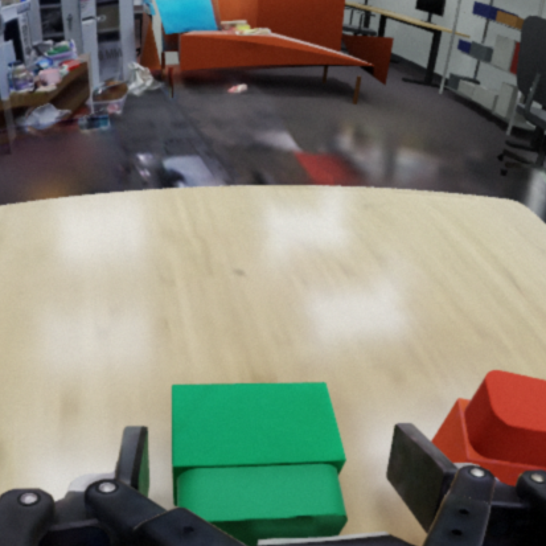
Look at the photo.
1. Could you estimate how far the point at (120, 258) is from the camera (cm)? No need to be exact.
30 centimetres
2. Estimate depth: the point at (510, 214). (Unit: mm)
458 millimetres
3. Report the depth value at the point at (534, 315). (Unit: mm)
318 millimetres
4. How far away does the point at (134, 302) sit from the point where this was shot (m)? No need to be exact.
0.27 metres
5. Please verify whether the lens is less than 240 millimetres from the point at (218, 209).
Nope
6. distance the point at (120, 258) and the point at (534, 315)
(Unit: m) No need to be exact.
0.29 metres
